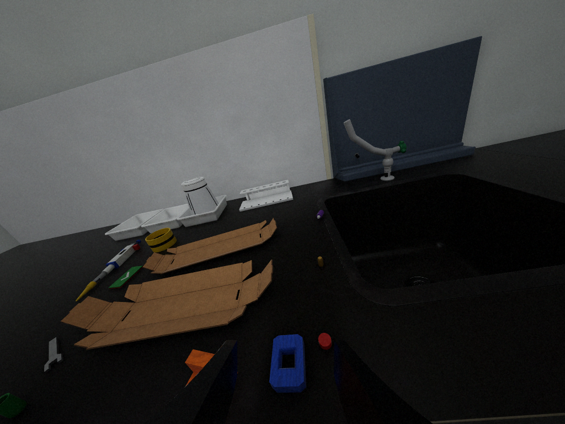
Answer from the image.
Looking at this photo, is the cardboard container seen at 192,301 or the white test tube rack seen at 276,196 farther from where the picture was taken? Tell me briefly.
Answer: The white test tube rack.
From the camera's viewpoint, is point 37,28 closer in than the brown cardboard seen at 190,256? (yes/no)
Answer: No.
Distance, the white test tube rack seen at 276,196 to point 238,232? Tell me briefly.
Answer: It's about 0.295m.
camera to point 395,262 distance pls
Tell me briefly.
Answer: Point 395,262 sits about 0.754m away.
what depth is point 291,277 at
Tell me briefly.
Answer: 0.390m.
